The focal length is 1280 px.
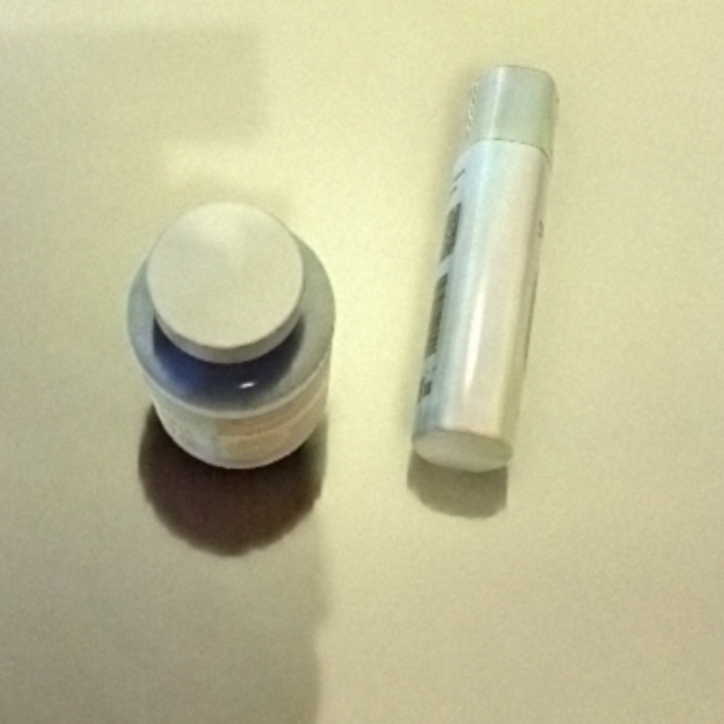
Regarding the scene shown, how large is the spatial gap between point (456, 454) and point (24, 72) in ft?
0.66

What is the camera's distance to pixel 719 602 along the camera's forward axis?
0.39 meters

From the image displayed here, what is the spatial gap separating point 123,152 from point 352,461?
0.430ft

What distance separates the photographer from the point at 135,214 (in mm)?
423

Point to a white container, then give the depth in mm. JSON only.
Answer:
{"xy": [498, 227], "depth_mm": 378}

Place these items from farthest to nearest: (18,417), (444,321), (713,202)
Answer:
(713,202) > (18,417) > (444,321)

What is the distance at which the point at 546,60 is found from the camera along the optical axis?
448 mm

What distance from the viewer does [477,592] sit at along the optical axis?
39.1 centimetres

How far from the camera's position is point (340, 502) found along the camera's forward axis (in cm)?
39.7

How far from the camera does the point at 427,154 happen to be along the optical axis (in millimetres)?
434

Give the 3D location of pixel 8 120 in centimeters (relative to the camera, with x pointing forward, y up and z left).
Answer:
(43.1, 8.3, 12.2)

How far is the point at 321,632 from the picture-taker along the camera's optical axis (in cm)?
38.5

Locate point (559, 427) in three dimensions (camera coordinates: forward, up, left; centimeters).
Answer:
(40.8, -2.0, -6.1)

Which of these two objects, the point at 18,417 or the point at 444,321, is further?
the point at 18,417

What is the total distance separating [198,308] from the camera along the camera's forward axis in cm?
31.1

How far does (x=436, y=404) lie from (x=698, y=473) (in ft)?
0.31

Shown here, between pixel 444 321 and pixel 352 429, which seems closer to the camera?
pixel 444 321

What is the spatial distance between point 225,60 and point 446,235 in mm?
110
